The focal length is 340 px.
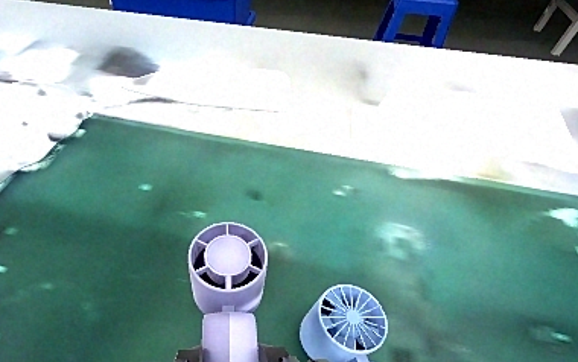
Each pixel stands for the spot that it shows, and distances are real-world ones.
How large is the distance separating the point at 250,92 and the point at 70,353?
43.5 cm

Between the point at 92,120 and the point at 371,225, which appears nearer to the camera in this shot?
the point at 371,225

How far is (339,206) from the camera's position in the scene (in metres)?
0.430

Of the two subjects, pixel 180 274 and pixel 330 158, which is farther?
pixel 330 158

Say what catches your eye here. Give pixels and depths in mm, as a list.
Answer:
- fan (227, 346): 186 mm

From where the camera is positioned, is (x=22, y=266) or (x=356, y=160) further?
(x=356, y=160)

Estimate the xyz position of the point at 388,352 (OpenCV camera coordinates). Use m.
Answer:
(0.085, 0.154, 0.306)

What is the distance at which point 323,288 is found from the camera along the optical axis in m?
0.342

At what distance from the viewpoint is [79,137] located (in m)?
0.453

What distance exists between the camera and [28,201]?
14.06 inches

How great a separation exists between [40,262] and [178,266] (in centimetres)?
14.5

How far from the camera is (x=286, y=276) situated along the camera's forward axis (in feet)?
1.131

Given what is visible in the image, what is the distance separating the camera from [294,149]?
49.8 cm

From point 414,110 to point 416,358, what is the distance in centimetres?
38.4

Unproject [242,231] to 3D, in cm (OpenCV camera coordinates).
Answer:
(-3.5, 3.7, 23.3)

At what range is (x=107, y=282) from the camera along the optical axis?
302mm

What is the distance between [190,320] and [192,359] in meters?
0.148

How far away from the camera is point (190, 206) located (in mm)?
393
